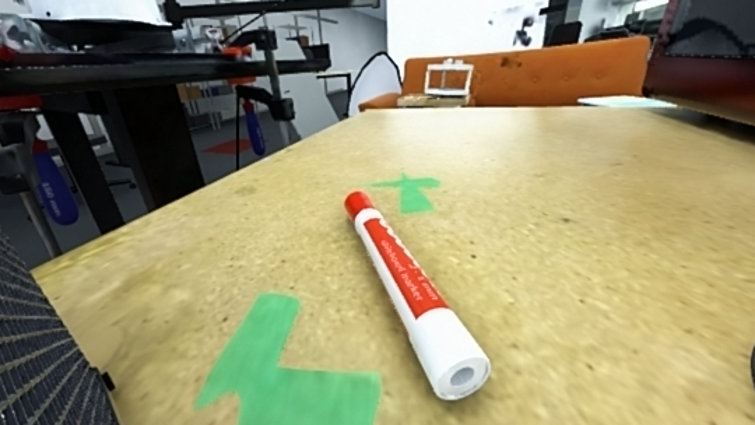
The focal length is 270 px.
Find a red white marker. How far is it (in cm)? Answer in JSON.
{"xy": [456, 350], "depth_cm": 7.8}
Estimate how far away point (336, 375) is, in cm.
9.1
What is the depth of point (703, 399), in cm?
7.7
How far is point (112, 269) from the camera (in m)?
0.154
